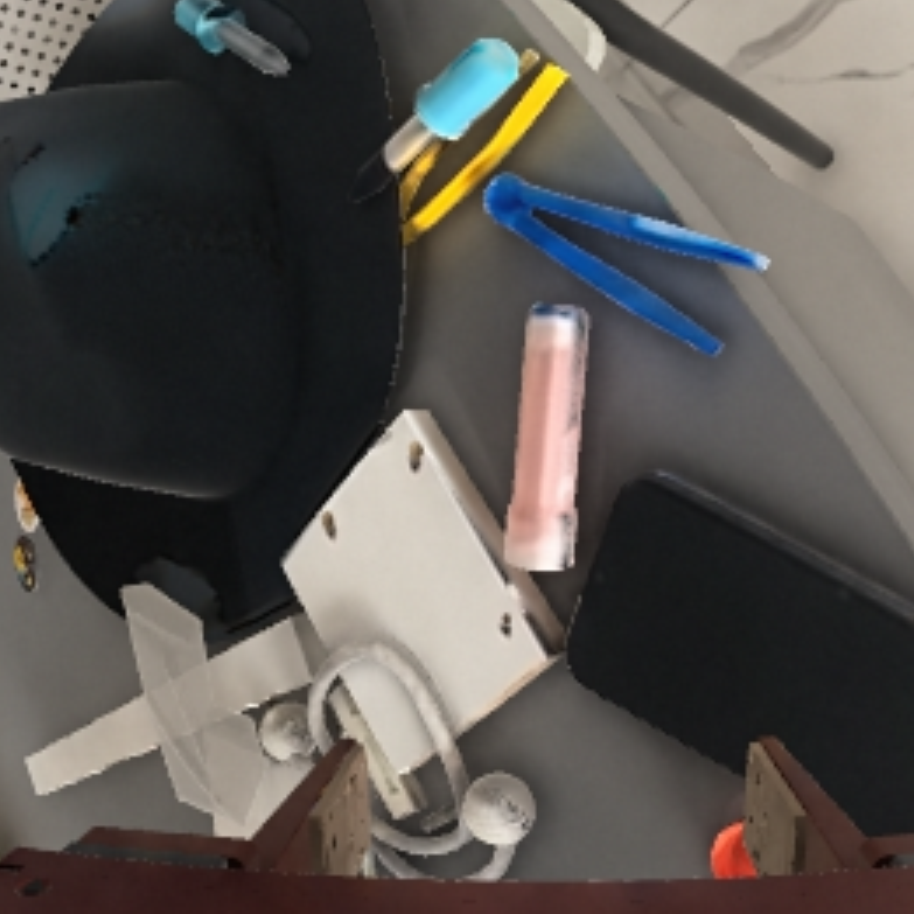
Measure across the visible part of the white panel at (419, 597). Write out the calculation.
True span ≈ 11.1 cm
Edges: (346, 480), (490, 711)
Span in the image = √((490 - 346)² + (711 - 480)²) = 272 px
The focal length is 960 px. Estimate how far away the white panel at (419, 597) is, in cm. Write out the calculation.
Depth = focal length × true span / span in the image = 960 × 11.1 / 272 = 39.2 cm
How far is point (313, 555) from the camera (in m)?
0.404
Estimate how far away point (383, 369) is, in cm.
37.7
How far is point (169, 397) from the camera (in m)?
0.374
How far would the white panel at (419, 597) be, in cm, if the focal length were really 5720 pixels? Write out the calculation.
Depth = focal length × true span / span in the image = 5720 × 11.1 / 272 = 233.4 cm
